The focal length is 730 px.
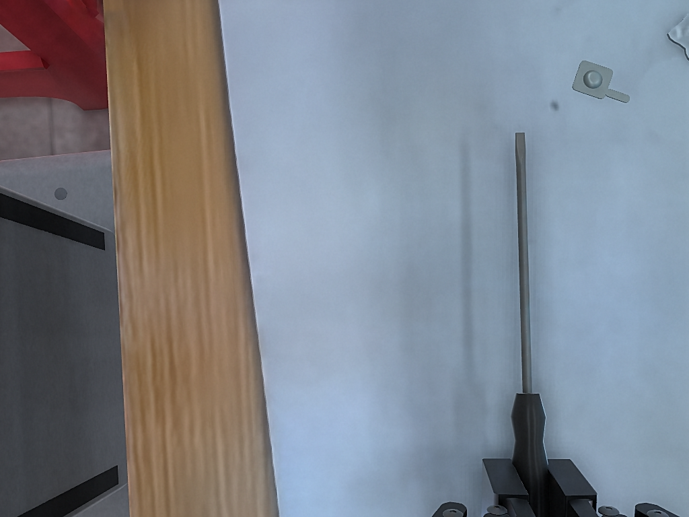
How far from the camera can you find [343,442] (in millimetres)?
208

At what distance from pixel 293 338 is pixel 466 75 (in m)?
0.093

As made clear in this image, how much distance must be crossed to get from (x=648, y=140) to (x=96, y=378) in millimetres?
479

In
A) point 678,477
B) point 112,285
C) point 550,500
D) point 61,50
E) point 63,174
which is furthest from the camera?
point 61,50

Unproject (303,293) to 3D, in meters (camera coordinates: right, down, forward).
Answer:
(-0.012, 0.010, 0.212)

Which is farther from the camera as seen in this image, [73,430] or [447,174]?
[73,430]

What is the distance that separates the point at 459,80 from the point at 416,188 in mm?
35

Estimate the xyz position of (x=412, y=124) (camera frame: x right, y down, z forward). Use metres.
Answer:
(0.020, -0.040, 0.217)

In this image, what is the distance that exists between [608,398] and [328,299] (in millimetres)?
84

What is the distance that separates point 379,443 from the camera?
0.681 ft

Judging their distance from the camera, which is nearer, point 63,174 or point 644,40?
point 644,40

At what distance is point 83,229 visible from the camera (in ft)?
1.895

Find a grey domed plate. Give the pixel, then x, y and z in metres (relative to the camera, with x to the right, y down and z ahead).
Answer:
[591,76], at (0.073, -0.053, 0.214)

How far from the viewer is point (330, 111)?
218 mm

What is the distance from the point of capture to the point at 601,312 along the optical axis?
209mm

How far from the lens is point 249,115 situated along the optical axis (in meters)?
0.218

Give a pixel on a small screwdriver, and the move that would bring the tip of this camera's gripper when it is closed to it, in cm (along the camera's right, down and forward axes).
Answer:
(536, 473), offset (0.0, -0.7, -0.9)

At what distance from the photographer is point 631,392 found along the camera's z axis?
0.207 meters

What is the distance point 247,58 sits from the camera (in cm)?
22.0
